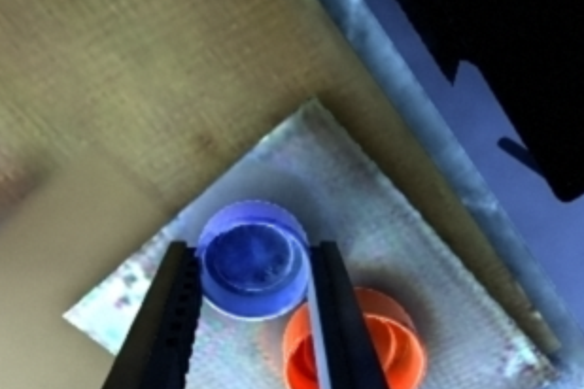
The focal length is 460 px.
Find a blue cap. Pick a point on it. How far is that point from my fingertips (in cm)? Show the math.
Where the fingertips would meet: at (253, 266), depth ≈ 10.7 cm
Blue cap: at (259, 274), depth ≈ 11.1 cm
Ahead = object depth - fingertip depth = 11.1 - 10.7 = 0.4 cm
Right of the fingertips ≈ 0.1 cm
Down from the fingertips ≈ 0.3 cm
Total distance = √(ahead² + right² + down²) = √(0.4² + 0.1² + 0.3²) = 0.5 cm
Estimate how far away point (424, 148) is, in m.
0.113
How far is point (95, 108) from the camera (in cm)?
10.7
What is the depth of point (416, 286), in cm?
12.6
